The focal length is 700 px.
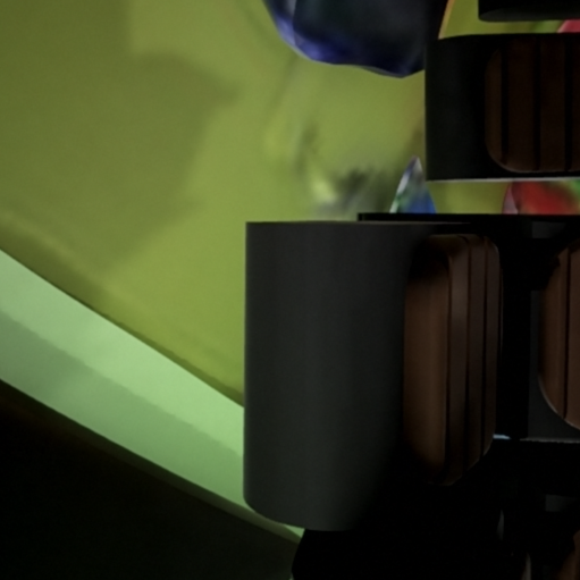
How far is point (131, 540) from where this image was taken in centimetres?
15.9

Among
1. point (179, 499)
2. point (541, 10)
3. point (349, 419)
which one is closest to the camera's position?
point (349, 419)

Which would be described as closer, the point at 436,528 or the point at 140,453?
the point at 436,528

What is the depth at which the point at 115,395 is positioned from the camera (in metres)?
0.154

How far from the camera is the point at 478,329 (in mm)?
54

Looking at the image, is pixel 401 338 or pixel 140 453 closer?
pixel 401 338

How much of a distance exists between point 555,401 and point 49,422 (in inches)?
4.03

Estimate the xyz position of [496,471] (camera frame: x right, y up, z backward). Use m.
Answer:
(0.019, -0.017, -0.069)

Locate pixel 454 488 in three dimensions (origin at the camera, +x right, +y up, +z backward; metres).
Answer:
(0.015, -0.018, -0.068)

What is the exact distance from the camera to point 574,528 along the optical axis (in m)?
0.065

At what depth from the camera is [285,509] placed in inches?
1.82

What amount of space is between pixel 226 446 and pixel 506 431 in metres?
0.118

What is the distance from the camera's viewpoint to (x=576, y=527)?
6.5 centimetres

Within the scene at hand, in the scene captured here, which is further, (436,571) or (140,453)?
(140,453)

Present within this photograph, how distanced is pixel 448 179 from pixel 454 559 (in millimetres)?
57

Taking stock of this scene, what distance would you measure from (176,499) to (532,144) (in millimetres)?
112

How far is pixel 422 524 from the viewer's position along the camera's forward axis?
58 mm

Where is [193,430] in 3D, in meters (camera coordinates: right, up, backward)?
(-0.023, -0.034, -0.170)

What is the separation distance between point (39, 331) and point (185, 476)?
0.058 m

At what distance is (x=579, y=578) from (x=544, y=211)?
155mm

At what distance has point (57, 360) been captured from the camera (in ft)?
0.468

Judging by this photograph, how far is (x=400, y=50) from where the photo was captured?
0.349ft

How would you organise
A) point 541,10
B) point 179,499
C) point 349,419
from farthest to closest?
point 179,499 > point 541,10 > point 349,419
